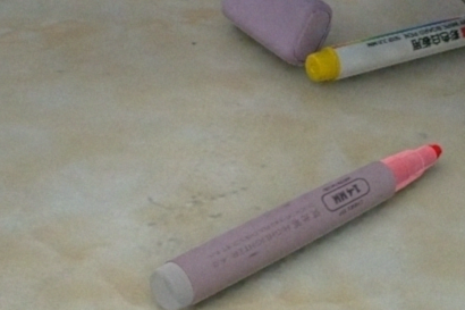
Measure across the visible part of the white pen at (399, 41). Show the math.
Real size ≈ 1.1 cm
Opposite edges: (397, 30), (405, 61)
Size in the image = √((405 − 397)² + (61 − 30)²) = 32 px
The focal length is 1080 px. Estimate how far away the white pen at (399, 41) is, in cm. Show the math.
Depth = focal length × real size / size in the image = 1080 × 1.1 / 32 = 37.1 cm
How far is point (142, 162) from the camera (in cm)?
30.9
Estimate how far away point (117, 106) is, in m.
0.334
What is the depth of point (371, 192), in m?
0.290
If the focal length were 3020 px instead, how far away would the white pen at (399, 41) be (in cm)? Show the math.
Depth = focal length × real size / size in the image = 3020 × 1.1 / 32 = 103.8 cm
